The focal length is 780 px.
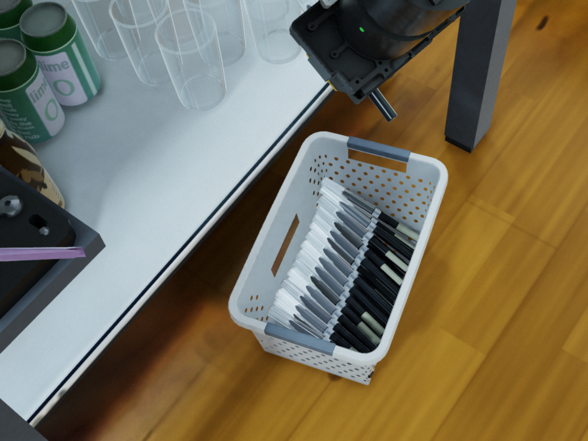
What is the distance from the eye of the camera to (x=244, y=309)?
0.804 meters

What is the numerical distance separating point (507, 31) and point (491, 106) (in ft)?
0.412

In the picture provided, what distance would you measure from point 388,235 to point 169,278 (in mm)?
265

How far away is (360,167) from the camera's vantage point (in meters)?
0.896

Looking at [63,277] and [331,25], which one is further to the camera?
[331,25]

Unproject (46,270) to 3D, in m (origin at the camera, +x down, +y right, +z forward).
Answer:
(0.024, -0.116, 0.368)

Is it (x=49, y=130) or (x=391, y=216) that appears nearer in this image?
(x=49, y=130)

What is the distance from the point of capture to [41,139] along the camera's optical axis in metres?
0.864

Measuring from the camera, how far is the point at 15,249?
25.5 centimetres

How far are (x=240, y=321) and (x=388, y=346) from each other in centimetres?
14.6

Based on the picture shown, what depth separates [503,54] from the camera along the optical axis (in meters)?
0.885

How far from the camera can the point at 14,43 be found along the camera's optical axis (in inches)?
31.78

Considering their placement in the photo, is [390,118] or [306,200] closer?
[390,118]

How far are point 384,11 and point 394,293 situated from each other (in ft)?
1.599

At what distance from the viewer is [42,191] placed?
30.30 inches

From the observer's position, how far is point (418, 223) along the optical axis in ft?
3.059

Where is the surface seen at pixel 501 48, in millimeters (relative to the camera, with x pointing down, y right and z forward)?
(-190, 230, 867)
